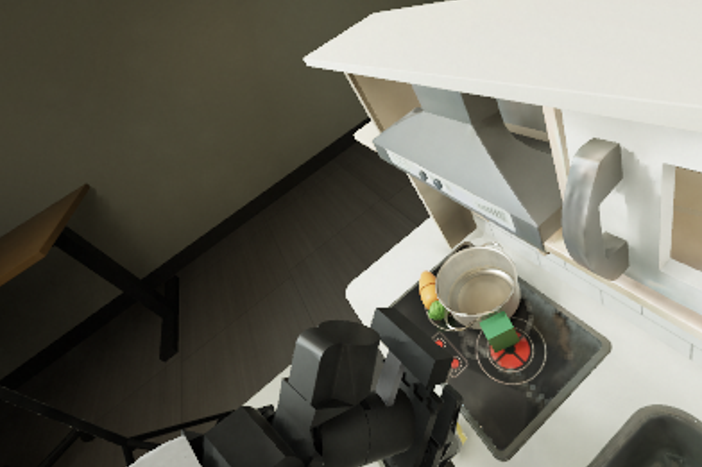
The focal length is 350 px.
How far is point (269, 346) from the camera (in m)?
1.433
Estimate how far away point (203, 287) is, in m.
1.983
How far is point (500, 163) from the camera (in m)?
0.287
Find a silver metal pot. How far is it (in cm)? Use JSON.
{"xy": [479, 276], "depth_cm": 57.6}
